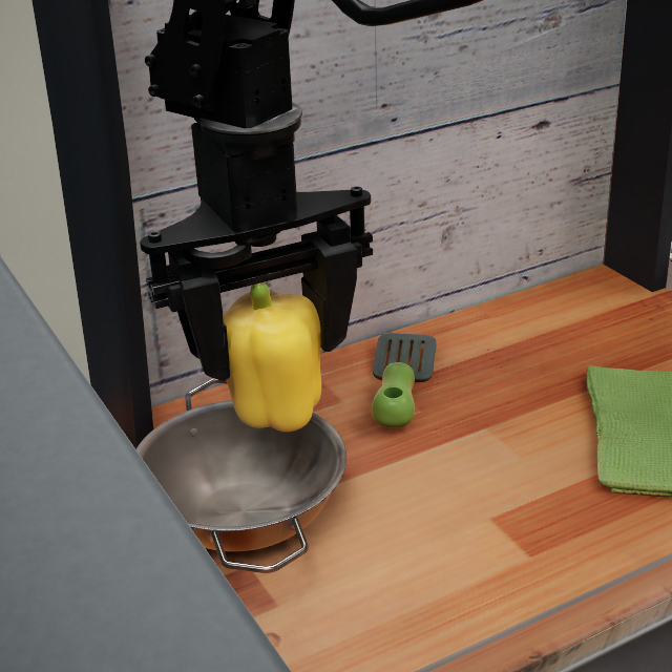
**Question:** From the yellow pepper at x=286, y=350, how far is the spot at pixel x=545, y=391?
A. 7.6 in
B. 12.0 in
**Answer:** A.

**Question:** Give me the range from the camera to the yellow pepper at x=286, y=350.
A. 19.3 in
B. 39.0 in
C. 78.9 in
**Answer:** A.

**Question:** If I'm looking through this camera, how far away is the spot at pixel x=592, y=120?
A. 57.3 in
B. 27.1 in
C. 256.4 in
D. 121.2 in
**Answer:** B.

**Question:** The spot at pixel x=269, y=20 is how far from the camera?
A. 18.0 in
B. 8.5 in
C. 38.2 in
D. 4.0 in
**Answer:** A.

**Question:** how far is it the spot at pixel x=486, y=100 to the spot at pixel x=187, y=77
A. 9.8 in
B. 5.5 in
**Answer:** A.

